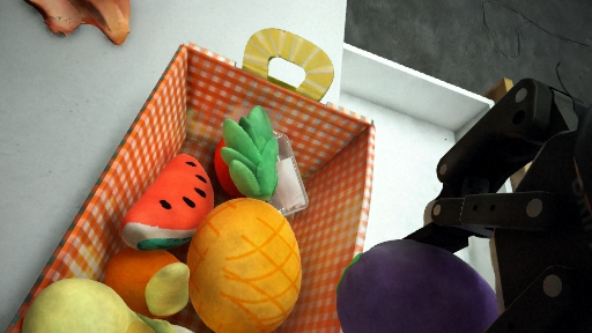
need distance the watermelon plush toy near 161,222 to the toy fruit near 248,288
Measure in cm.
~7.1 cm
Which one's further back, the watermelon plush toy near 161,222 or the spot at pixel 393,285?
the watermelon plush toy near 161,222
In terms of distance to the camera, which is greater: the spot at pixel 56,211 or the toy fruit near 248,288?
the spot at pixel 56,211
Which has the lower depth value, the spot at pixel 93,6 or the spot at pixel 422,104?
the spot at pixel 93,6
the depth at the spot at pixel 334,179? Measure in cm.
~37.3 cm
